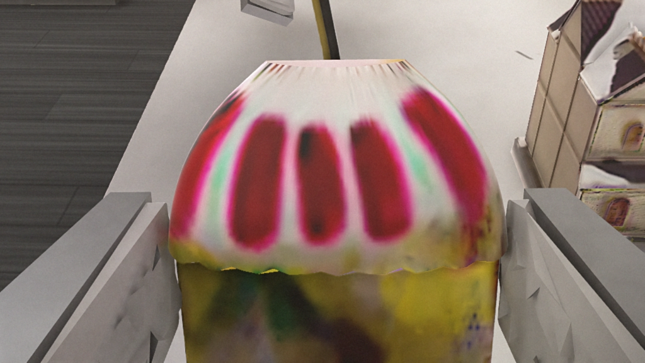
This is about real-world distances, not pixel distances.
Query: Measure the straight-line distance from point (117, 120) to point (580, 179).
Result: 169.3 cm
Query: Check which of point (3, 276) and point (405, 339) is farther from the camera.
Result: Point (3, 276)
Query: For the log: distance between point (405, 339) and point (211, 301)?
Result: 2.2 cm
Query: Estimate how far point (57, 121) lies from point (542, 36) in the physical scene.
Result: 160.0 cm
